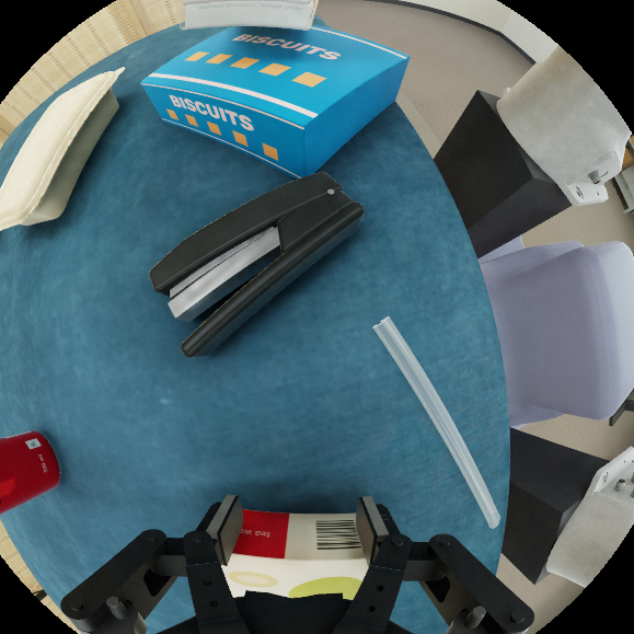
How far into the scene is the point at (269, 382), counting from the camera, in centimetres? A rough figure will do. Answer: 14
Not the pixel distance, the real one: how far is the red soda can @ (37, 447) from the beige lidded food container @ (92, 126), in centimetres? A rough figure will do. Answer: 30
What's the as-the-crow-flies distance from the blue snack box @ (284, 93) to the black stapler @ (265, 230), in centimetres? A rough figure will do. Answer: 8
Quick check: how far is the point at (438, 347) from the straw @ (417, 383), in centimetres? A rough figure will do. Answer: 3
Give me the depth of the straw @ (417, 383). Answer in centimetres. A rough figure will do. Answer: 14
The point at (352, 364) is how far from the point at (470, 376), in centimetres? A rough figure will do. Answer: 8
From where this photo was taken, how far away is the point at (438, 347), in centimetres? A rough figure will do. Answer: 15
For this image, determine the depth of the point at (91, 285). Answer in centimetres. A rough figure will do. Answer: 14
